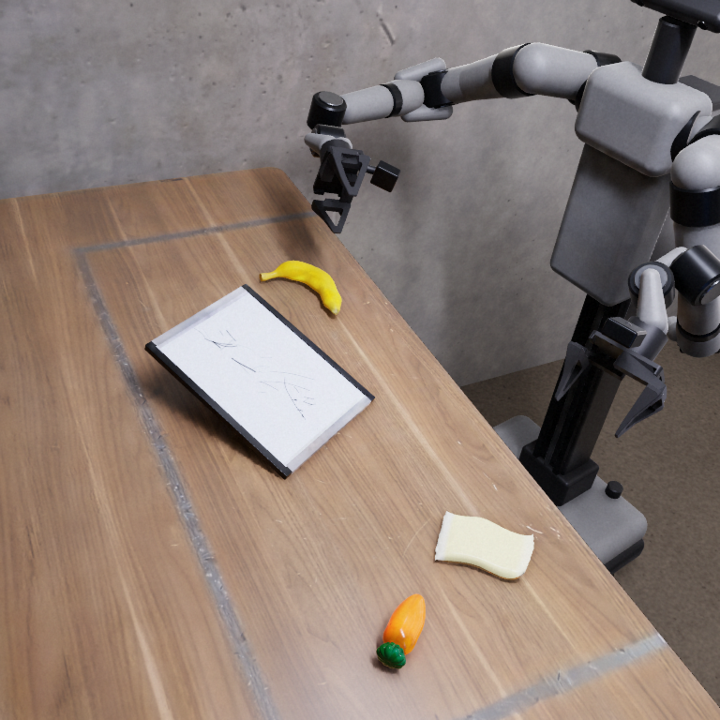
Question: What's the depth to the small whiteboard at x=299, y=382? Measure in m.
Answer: roughly 1.18 m

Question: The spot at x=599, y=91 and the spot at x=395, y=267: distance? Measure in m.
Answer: roughly 0.90 m

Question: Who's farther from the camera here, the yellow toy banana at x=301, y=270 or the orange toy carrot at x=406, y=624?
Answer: the yellow toy banana

